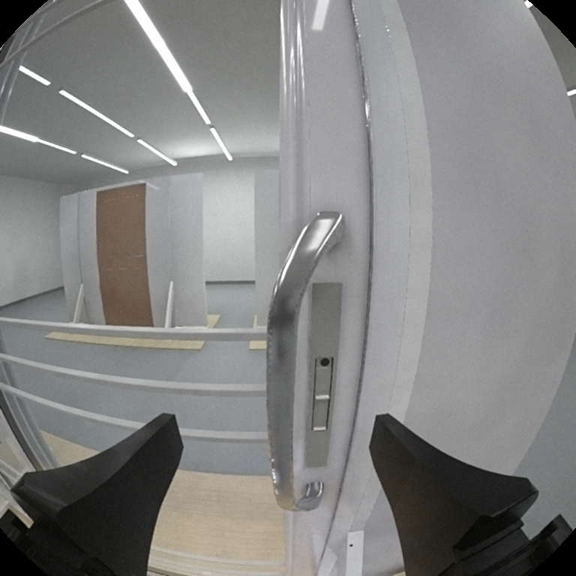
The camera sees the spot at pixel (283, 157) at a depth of 200 mm.
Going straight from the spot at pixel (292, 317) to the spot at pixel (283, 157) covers 134 mm.
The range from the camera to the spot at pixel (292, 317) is 164 mm.
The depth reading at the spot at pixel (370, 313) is 224 mm.
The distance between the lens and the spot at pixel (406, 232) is 211 mm.
